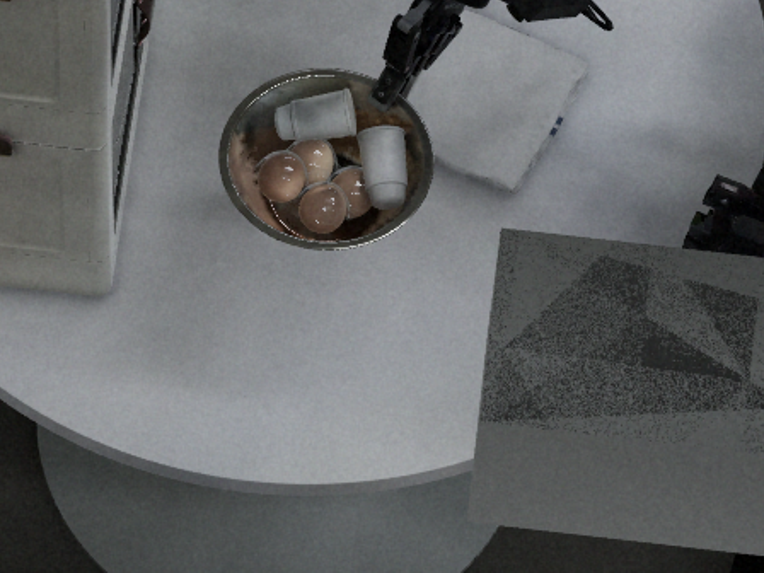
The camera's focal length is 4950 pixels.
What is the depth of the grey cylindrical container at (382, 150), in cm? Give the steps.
Real size ≈ 7.5 cm
Edges: (380, 126), (384, 209)
Apparent size = √((384 − 380)² + (209 − 126)²) = 83 px
Depth = focal length × real size / apparent size = 4950 × 7.5 / 83 = 447.3 cm
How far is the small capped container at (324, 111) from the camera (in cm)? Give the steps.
Real size ≈ 7.3 cm
Edges: (274, 124), (354, 111)
Apparent size = √((354 − 274)² + (124 − 111)²) = 81 px
Depth = focal length × real size / apparent size = 4950 × 7.3 / 81 = 446.1 cm
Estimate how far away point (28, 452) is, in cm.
542.6
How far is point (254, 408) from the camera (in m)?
4.622
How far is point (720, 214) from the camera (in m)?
4.446
